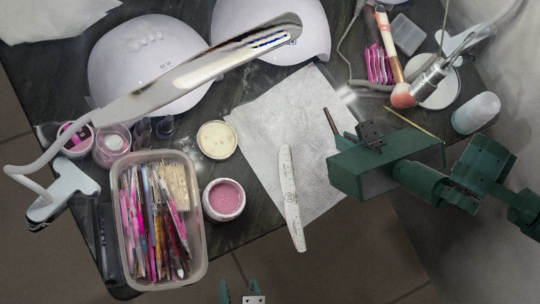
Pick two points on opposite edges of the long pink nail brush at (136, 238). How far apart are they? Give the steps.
Actual size ≈ 8.7 cm
Edges: (133, 217), (143, 276)
Apparent size = √((143 - 133)² + (276 - 217)²) = 60 px
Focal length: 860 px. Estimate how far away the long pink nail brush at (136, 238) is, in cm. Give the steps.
Depth = focal length × actual size / apparent size = 860 × 8.7 / 60 = 124.7 cm
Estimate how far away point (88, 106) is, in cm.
129.2
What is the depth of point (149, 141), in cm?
125.2
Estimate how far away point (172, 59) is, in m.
1.26
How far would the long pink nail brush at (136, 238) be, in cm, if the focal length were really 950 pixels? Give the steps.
Depth = focal length × actual size / apparent size = 950 × 8.7 / 60 = 137.8 cm
